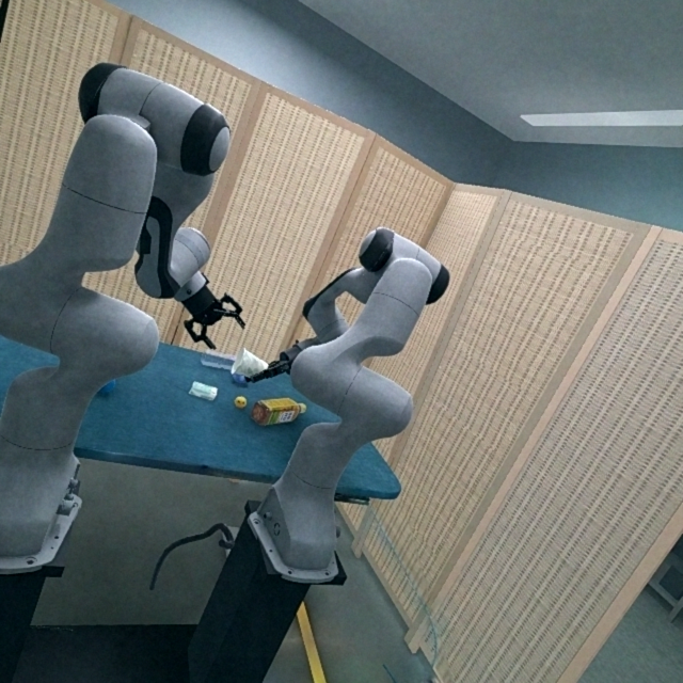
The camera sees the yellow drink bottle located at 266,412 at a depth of 1.41 meters.
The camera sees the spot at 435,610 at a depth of 1.81 meters.
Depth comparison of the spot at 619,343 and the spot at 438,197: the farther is the spot at 438,197.
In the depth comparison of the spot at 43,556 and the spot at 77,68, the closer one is the spot at 43,556.
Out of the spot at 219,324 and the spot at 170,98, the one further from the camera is the spot at 219,324.
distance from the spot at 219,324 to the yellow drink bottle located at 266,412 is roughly 0.90 meters
